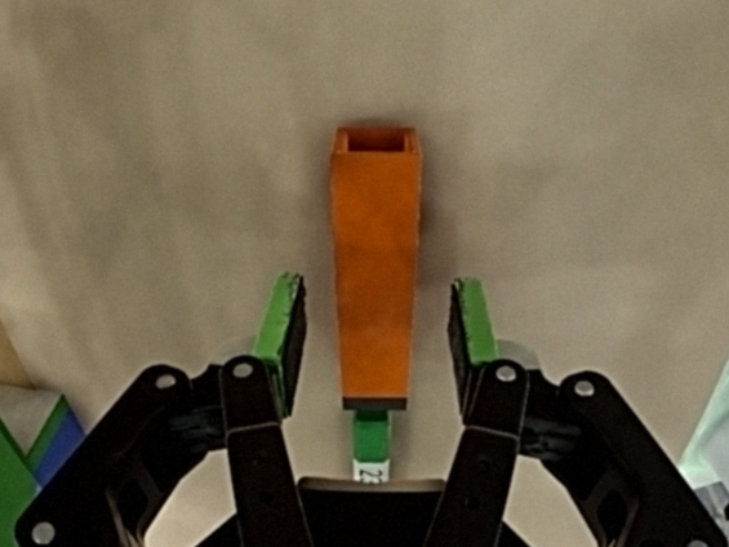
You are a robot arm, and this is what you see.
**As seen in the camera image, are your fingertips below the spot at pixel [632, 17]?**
yes

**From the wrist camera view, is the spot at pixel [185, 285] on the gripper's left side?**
yes

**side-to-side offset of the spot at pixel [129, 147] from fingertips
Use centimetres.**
8.5 to the left

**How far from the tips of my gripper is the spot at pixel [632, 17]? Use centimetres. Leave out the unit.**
12.2

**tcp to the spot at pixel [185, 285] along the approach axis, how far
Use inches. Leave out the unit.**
0.7

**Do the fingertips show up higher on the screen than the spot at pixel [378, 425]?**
yes

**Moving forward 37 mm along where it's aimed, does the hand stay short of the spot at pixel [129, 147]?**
no

